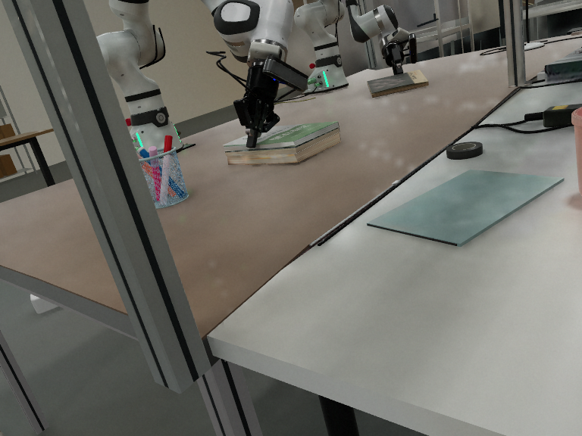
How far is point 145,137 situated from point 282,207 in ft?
2.920

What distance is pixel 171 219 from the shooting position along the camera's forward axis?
83.6 centimetres

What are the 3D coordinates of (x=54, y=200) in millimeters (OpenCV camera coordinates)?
(-633, -48, 1250)

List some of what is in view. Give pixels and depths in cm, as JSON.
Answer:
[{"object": "black tape roll", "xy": [455, 151], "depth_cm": 79.4}, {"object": "book", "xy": [307, 144], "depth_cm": 103.1}, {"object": "pale teal rectangular sheet", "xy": [491, 196], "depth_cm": 60.5}, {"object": "mesh pen cup", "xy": [170, 203], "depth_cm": 92.2}]

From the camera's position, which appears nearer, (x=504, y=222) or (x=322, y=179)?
(x=504, y=222)

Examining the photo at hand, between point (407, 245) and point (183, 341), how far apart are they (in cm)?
27.0

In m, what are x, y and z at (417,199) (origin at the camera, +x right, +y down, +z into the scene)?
(0.177, -0.026, 0.654)

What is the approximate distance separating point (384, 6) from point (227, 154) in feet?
3.651

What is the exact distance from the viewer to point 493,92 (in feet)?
4.197

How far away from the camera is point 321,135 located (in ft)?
3.500

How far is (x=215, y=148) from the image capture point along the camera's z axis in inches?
56.81

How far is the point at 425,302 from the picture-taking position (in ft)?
1.387

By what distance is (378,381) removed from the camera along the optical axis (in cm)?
34.2

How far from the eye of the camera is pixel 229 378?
53.6 centimetres

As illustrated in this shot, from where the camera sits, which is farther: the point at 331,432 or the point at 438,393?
the point at 331,432

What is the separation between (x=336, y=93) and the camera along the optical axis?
210.8 cm

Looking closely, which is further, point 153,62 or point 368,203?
point 153,62

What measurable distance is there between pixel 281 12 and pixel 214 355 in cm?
83.6
